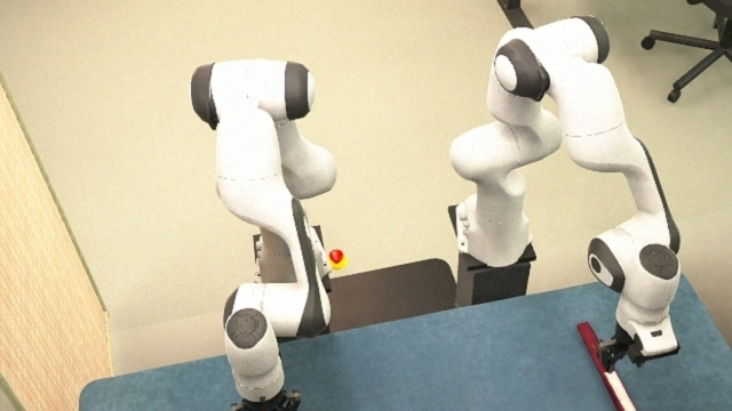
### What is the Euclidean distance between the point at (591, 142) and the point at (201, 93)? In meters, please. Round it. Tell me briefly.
Best guess: 0.7 m.

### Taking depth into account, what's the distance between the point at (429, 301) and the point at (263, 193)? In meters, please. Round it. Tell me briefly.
Looks like 1.3 m.

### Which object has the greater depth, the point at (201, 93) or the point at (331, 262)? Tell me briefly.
The point at (331, 262) is the farther one.

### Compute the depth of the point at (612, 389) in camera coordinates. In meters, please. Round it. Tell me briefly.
Roughly 1.8 m from the viewpoint.

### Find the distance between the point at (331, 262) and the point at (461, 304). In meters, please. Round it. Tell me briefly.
approx 0.5 m

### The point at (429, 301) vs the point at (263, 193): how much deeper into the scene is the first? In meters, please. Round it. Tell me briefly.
My estimate is 1.2 m.

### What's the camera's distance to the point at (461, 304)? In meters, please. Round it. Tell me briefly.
The point at (461, 304) sits about 2.3 m away.

